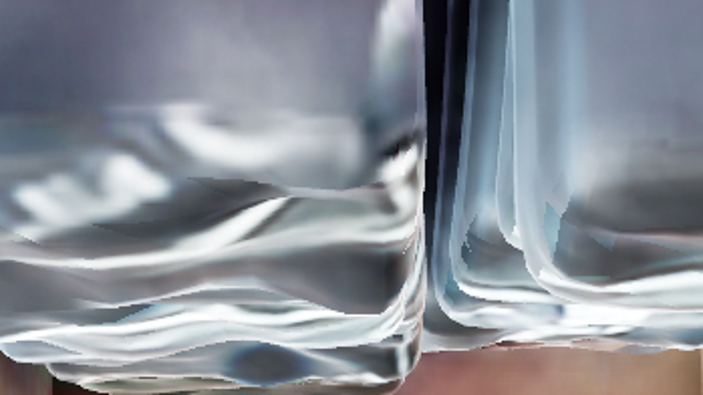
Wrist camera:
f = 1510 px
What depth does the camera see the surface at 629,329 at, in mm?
327 millimeters.
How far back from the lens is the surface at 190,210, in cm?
13.7 centimeters.
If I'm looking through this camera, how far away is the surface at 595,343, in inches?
14.3 inches.
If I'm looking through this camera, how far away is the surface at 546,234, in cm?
15.1 centimeters.
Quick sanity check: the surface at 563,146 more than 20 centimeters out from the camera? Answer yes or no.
No.
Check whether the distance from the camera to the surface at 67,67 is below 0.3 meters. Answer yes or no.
Yes.
